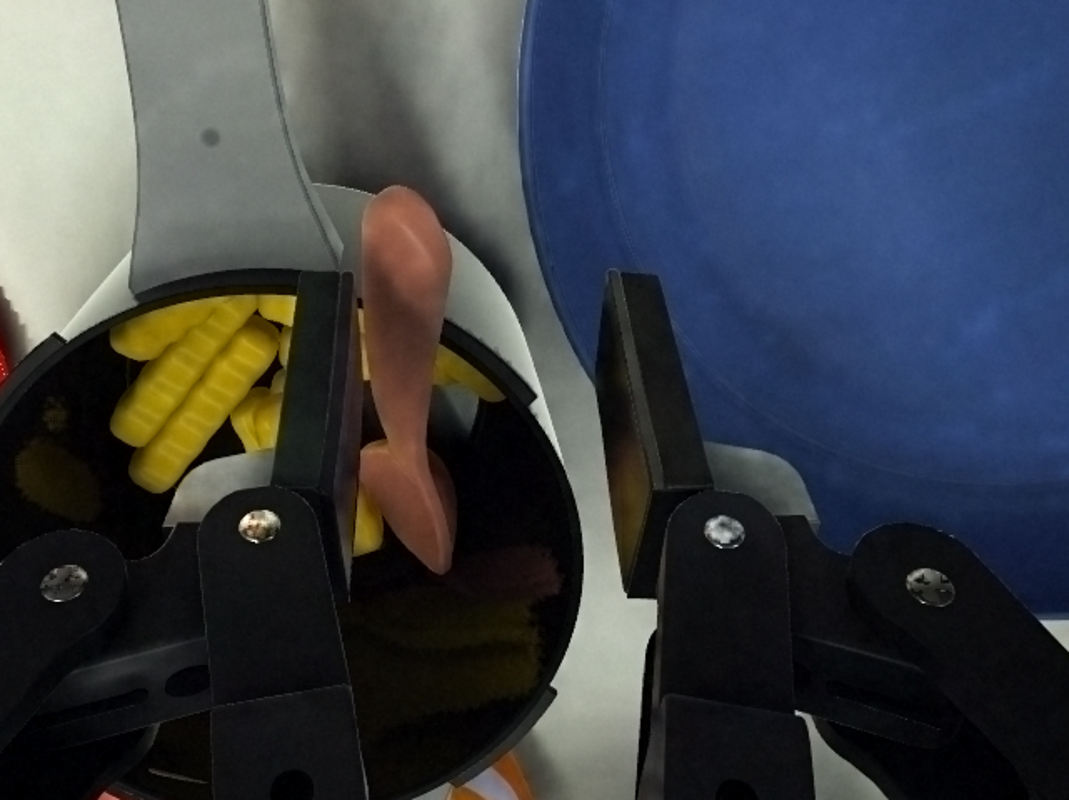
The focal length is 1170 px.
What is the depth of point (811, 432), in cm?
28.5
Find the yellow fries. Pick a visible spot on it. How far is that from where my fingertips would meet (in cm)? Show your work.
Where the fingertips would meet: at (474, 333), depth ≈ 16.1 cm
Yellow fries: at (247, 369), depth ≈ 27.2 cm
Ahead = object depth − fingertip depth = 27.2 − 16.1 = 11.1 cm
Right of the fingertips ≈ -4.9 cm
Down from the fingertips ≈ 1.8 cm
Total distance = √(ahead² + right² + down²) = √(11.1² + (-4.9)² + 1.8²) = 12.3 cm
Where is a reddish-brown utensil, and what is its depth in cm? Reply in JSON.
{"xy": [399, 324], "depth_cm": 17.0}
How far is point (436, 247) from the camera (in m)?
0.154
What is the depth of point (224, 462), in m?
0.134
